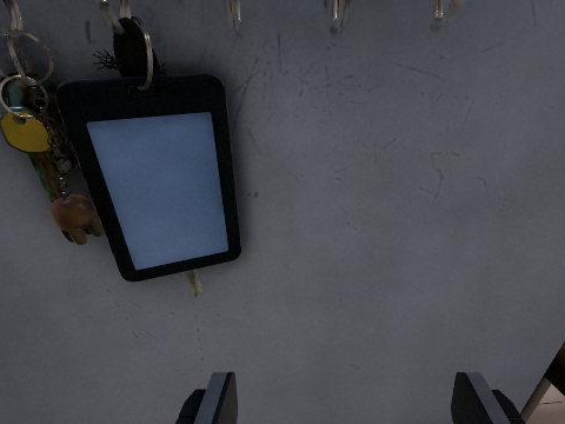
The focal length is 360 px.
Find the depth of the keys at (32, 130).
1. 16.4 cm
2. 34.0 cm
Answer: 1
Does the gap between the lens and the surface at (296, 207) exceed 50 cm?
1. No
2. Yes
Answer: 1
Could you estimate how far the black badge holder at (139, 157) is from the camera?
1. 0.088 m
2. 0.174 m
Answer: 2
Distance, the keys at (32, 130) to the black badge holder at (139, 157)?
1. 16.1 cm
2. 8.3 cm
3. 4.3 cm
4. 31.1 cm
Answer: 3
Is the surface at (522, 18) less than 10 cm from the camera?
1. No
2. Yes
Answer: 1
